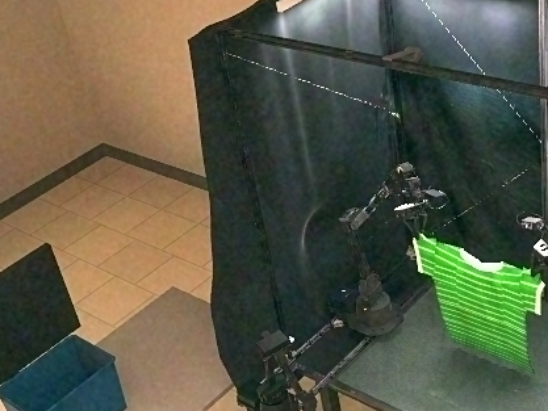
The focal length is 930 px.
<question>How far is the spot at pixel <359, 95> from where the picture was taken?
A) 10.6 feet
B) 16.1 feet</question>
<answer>A</answer>
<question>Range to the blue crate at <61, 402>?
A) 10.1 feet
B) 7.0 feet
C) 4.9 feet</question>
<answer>A</answer>
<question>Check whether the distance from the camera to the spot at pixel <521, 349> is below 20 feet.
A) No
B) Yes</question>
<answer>B</answer>
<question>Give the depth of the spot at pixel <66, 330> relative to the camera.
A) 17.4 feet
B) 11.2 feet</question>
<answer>B</answer>
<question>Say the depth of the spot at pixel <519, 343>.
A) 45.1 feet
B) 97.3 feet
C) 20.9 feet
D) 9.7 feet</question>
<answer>D</answer>
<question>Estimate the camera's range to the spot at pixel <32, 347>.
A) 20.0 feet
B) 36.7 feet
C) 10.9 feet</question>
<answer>C</answer>
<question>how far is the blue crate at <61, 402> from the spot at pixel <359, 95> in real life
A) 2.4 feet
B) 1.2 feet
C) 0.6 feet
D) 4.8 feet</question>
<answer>D</answer>
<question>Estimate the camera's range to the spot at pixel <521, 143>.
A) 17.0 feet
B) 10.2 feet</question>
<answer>B</answer>
